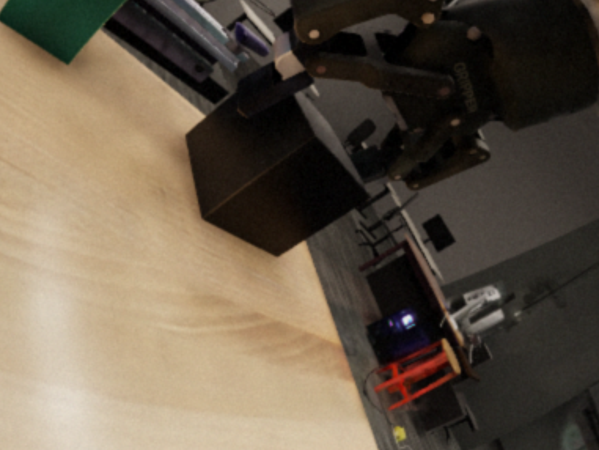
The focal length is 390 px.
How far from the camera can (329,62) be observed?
0.148m

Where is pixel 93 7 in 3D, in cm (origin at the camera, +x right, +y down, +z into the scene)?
(-8.8, -9.4, 13.2)

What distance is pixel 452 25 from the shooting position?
0.139m

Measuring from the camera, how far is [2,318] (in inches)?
2.84

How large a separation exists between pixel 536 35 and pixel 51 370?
0.201 m

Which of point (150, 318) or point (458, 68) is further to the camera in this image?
point (458, 68)

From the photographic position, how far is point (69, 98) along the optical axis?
0.140 m

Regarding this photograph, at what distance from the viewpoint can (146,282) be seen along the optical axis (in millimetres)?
127

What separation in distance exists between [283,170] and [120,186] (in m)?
0.072

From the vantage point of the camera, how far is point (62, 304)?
9.1cm

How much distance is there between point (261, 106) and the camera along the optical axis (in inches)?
6.68

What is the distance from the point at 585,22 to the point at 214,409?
213 millimetres

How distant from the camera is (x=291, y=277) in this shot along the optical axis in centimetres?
23.6

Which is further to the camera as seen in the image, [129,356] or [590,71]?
[590,71]

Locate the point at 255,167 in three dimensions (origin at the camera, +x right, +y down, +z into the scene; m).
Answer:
(-0.020, -0.026, 0.175)

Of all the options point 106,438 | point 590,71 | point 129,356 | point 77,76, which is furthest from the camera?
point 77,76

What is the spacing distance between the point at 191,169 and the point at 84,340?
0.418ft
